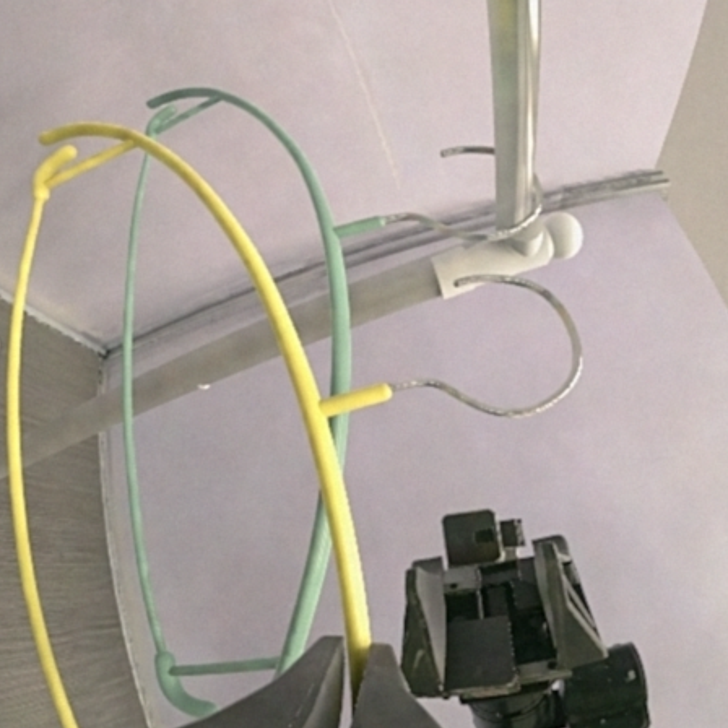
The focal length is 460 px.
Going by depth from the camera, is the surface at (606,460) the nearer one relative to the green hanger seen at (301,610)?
No.
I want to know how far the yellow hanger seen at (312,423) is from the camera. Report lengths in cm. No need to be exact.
It's roughly 12 cm from the lens.
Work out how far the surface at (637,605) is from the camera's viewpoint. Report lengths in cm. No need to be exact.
It's roughly 40 cm from the lens.
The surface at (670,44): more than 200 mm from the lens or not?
Yes.
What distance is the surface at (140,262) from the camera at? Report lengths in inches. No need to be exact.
I'd estimate 22 in.
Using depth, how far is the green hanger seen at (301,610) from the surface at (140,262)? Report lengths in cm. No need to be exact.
55 cm or so.
